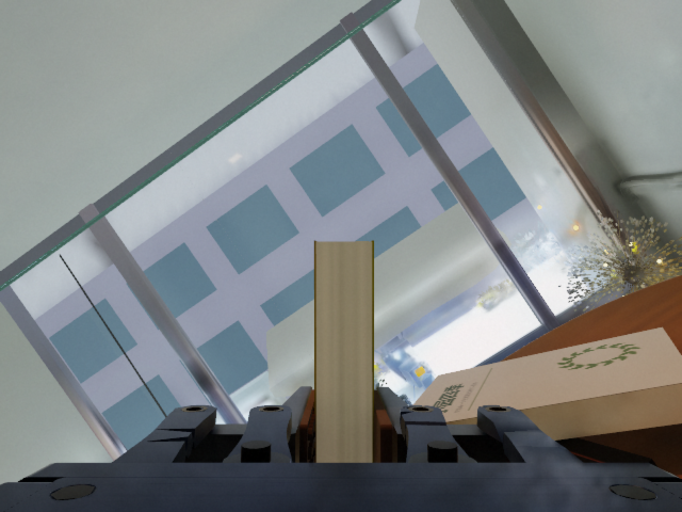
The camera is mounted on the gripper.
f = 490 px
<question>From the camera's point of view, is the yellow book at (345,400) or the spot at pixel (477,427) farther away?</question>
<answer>the yellow book at (345,400)</answer>
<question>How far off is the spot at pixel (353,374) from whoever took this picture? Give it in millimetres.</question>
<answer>142 millimetres</answer>
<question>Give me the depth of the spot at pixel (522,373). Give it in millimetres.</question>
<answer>433 millimetres</answer>
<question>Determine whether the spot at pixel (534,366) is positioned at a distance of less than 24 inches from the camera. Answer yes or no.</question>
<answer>yes</answer>
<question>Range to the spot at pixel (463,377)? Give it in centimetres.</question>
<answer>48.9 centimetres</answer>
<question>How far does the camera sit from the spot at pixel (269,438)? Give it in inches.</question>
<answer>3.6 inches</answer>
